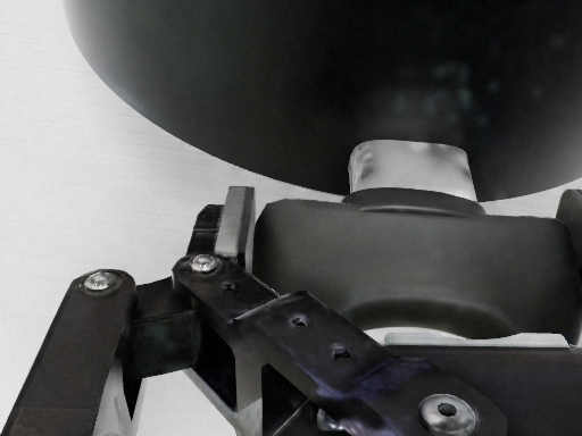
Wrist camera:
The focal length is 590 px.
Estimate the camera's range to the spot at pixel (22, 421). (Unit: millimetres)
78 mm.

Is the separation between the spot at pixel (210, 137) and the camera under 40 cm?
Yes.

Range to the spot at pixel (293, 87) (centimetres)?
14.7 cm.

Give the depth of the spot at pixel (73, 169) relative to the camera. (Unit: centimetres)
27.6 cm.

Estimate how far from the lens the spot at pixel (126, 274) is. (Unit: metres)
0.110 m.

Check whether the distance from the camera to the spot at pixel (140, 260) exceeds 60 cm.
No.

